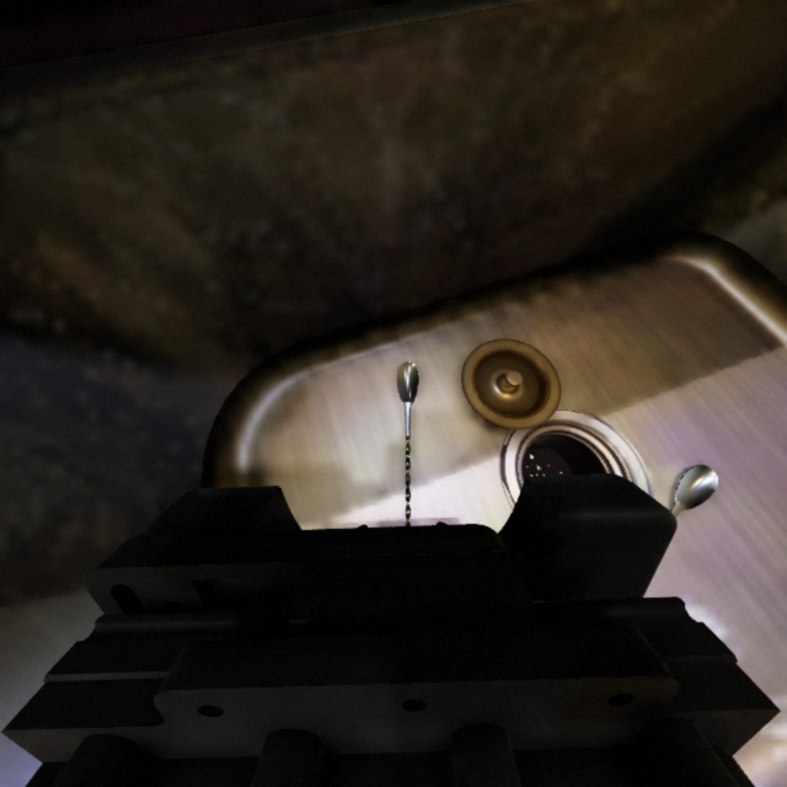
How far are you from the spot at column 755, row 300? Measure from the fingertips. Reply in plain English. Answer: Distance from the fingertips to the spot at column 755, row 300: 15.5 in.
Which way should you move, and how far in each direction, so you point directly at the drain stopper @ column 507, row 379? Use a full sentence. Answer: The planar move that aligns the end effector with the drain stopper @ column 507, row 379 is 3.4 in to the right and 2.6 in up.
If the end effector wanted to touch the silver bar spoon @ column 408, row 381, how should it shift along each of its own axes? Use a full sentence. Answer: In the end effector's own frame, reaching the silver bar spoon @ column 408, row 381 takes a move of 0.4 in to the right, 2.3 in up and 4.0 in forward.
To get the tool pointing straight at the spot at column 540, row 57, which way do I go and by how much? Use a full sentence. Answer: Aligning the claw with the spot at column 540, row 57 in the end effector's frame takes 2.3 in to the right and 8.9 in up.
